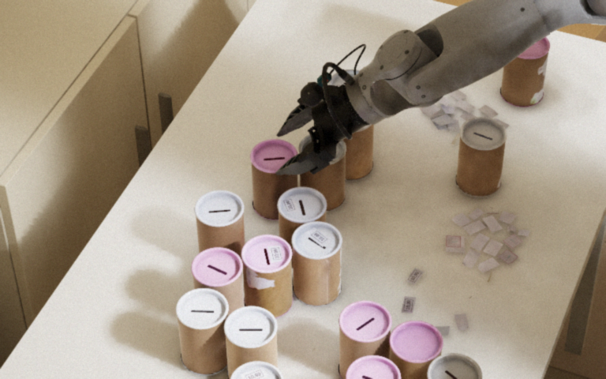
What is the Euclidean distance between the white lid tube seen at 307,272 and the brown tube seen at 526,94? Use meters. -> ~0.56 metres
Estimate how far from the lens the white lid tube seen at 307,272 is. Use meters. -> ~2.17 metres
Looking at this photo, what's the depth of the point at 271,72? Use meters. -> ~2.58 metres
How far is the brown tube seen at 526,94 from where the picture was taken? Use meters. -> ~2.49 metres
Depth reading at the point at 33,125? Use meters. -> ~2.53 metres
